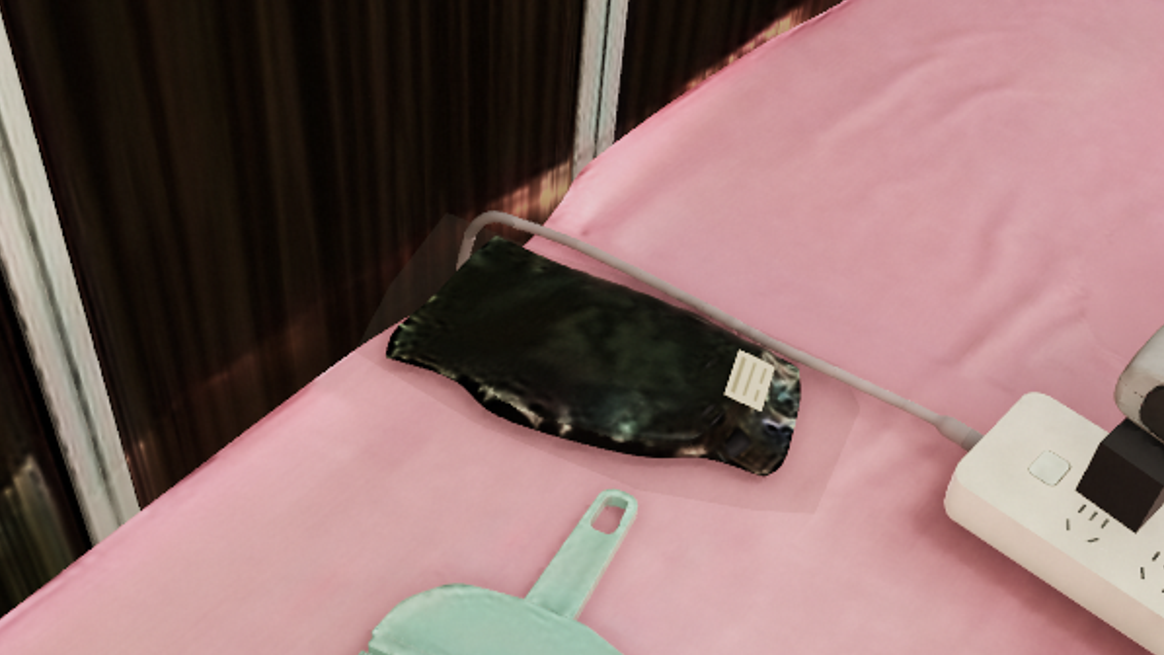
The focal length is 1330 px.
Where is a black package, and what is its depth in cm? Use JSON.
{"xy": [698, 437], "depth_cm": 66.2}
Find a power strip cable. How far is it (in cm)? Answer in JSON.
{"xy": [950, 425], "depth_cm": 69.6}
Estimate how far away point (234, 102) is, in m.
1.056
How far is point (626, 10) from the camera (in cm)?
130.9
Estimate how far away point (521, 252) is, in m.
0.748
